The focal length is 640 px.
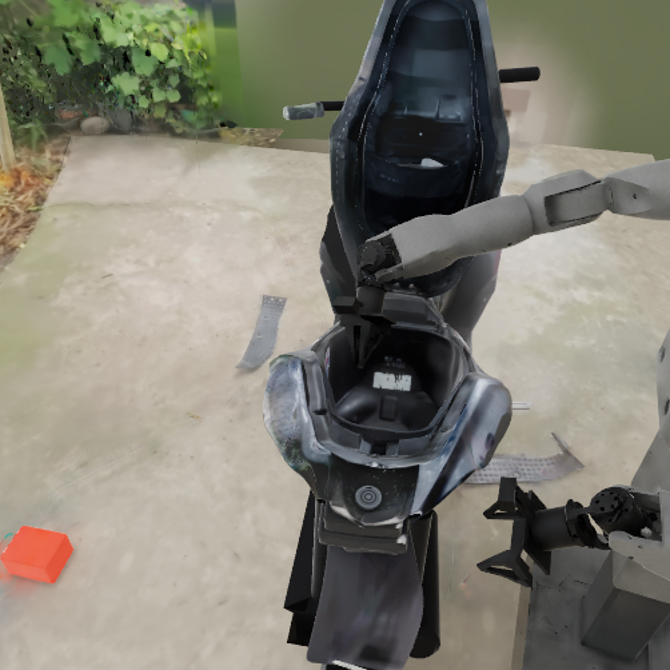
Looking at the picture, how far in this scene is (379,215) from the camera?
1.580 m

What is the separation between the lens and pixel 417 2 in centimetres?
134.7

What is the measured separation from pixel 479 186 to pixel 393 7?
452 mm

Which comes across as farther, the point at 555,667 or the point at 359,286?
the point at 555,667

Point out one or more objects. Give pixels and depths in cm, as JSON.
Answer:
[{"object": "black scooter seat", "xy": [393, 100], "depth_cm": 145.2}, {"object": "orange box", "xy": [28, 550], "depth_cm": 185.9}, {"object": "grey perforated strap", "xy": [264, 349], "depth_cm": 258.7}]

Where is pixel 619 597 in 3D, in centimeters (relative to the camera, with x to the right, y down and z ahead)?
(59.2, 54.2, 133.6)

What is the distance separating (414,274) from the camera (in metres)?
1.303

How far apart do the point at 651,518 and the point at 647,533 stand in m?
0.047

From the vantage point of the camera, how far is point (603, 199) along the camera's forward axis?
126.2 cm

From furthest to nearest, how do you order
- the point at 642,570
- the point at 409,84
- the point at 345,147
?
the point at 345,147 > the point at 409,84 > the point at 642,570

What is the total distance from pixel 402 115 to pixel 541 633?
1.258 metres

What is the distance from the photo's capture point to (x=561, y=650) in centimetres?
149.9

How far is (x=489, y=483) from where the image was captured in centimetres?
212.4

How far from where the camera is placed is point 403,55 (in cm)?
141.7

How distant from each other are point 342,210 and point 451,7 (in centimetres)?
52.4

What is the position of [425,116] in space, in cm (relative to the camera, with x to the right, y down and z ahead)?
(20.9, -50.4, 144.9)

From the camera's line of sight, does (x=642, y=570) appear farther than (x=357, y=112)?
No

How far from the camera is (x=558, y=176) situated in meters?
1.292
